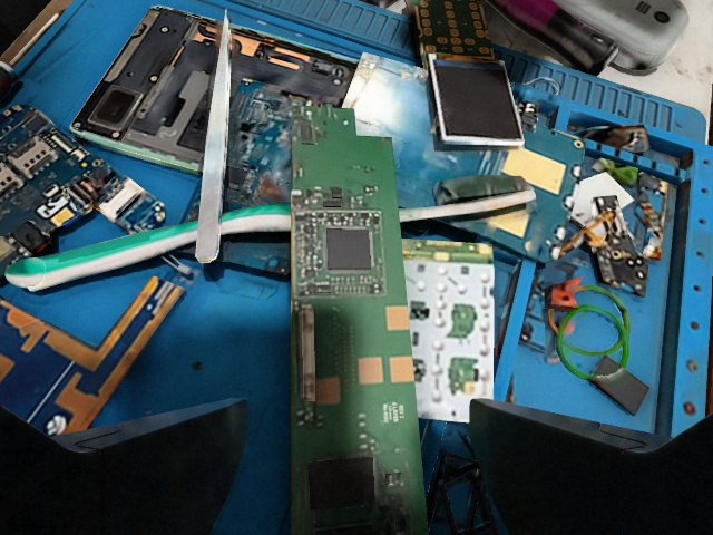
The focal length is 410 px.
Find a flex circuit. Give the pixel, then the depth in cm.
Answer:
[650, 210], 17.9 cm

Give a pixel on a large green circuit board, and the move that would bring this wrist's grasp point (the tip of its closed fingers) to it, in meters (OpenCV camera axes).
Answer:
(351, 311), offset (-0.002, -0.024, 0.036)

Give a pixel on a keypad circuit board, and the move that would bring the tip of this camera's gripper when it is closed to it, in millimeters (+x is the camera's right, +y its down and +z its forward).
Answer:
(450, 62), offset (42, -130, 84)

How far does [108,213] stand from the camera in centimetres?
16.1

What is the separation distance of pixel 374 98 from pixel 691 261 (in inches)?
5.79

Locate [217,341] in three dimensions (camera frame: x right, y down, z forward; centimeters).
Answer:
(-5.2, 2.8, 15.2)

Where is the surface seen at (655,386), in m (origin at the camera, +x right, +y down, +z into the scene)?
(0.114, 0.045, 0.156)

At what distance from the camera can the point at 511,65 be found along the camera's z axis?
204mm

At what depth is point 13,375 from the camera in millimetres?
140

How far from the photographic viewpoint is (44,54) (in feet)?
0.63

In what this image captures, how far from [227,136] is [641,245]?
18.0 centimetres

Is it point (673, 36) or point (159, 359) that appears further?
point (673, 36)

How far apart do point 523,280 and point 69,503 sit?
0.15 meters

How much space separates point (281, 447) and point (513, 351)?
8.9cm

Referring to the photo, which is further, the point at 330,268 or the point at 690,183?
the point at 690,183

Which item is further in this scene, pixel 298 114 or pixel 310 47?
pixel 310 47

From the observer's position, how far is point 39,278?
0.478ft

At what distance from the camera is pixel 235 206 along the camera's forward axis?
160mm

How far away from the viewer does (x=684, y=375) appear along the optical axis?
151 millimetres

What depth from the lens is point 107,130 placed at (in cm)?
17.2
